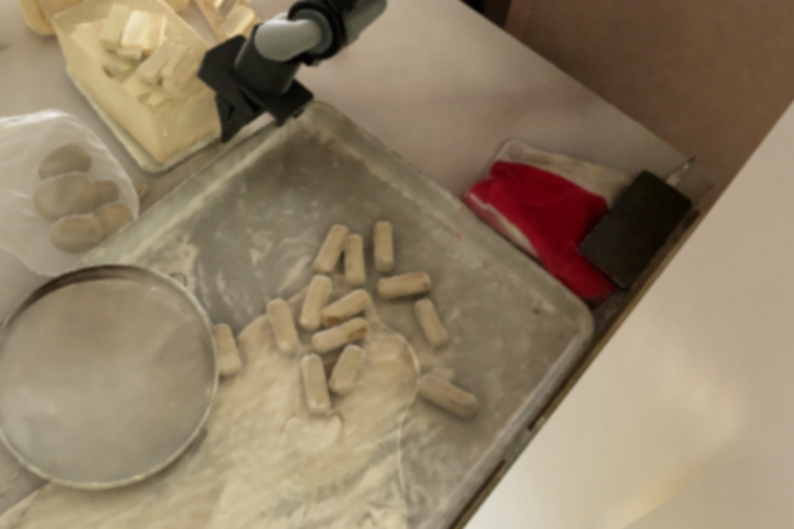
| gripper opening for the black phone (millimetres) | 70 |
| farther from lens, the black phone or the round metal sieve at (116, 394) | black phone |
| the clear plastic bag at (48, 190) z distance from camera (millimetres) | 756 |
